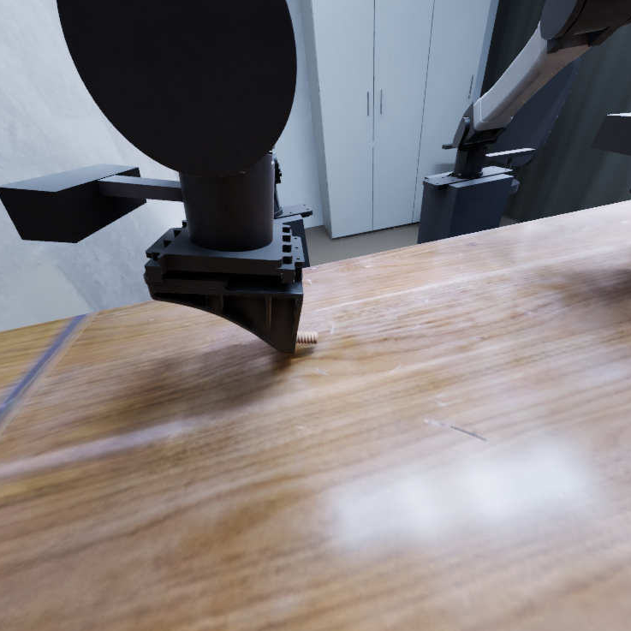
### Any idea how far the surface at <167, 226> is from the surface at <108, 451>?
Somewhere around 122.7 cm.

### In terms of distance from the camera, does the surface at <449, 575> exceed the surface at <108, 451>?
No.

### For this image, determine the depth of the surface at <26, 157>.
Estimated at 57.1 cm.

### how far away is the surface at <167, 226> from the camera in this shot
It's roughly 119.3 cm from the lens.

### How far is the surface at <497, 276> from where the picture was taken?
Estimated at 31.6 cm.

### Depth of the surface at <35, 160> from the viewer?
I'd estimate 59.0 cm.

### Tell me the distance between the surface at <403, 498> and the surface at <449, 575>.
Best guess: 3.5 cm.

